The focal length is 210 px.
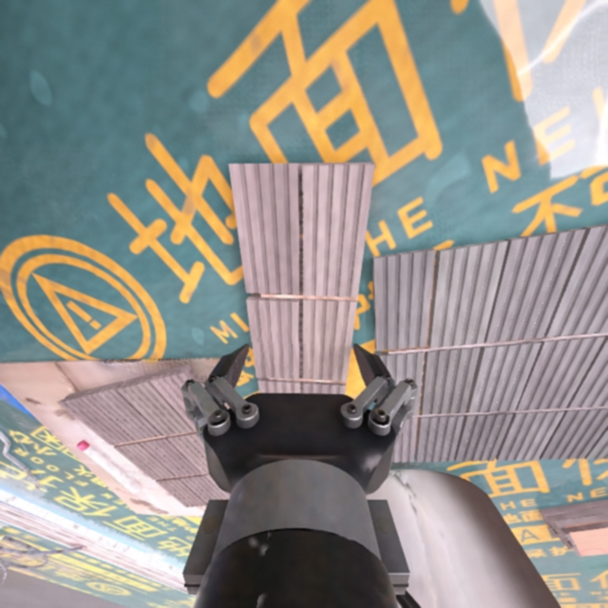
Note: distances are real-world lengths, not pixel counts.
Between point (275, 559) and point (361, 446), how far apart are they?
0.055 metres

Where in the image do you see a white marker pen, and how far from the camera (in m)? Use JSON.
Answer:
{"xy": [117, 475], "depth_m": 0.361}

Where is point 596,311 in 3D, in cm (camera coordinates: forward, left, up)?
(17.5, -24.3, -0.6)

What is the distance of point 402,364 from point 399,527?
0.686 feet

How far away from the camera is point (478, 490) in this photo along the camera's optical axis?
11.84 inches

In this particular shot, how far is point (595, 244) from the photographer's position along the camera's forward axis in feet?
0.503

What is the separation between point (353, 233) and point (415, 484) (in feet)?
1.138

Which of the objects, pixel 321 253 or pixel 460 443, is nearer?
pixel 321 253

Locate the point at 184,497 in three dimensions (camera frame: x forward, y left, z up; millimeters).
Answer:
(371, 210, -340)

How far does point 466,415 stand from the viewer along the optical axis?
0.244 meters

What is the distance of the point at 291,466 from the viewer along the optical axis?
72 millimetres

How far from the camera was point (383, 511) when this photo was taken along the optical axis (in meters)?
0.077

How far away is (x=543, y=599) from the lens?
8.27 inches

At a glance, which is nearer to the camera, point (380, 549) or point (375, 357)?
point (380, 549)

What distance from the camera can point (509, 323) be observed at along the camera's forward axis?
185 mm

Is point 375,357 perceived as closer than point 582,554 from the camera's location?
Yes

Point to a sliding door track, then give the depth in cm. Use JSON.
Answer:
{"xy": [92, 547], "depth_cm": 56.6}

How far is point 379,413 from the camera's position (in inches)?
3.99

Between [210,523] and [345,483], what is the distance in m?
0.049
